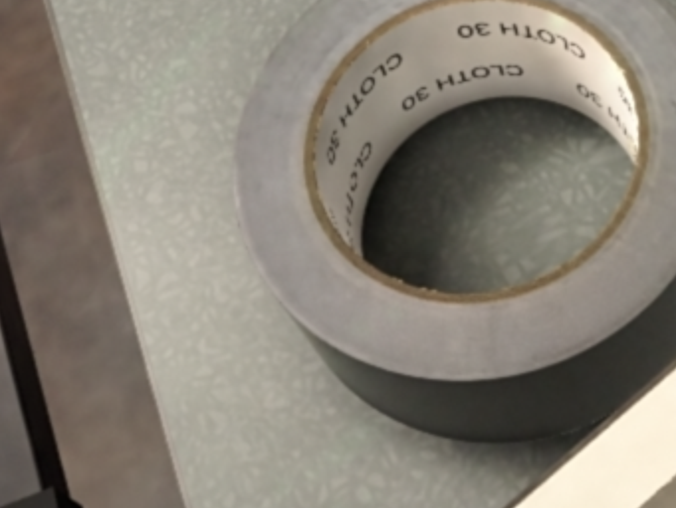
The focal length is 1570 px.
estimated depth of the spot at pixel (427, 308) (meters): 0.351
the spot at pixel (205, 417) z distance from camera (meters): 0.408
farther object (the spot at pixel (195, 459) | the spot at pixel (651, 199)): spot at pixel (195, 459)
the spot at pixel (326, 207) camera range (meters): 0.373
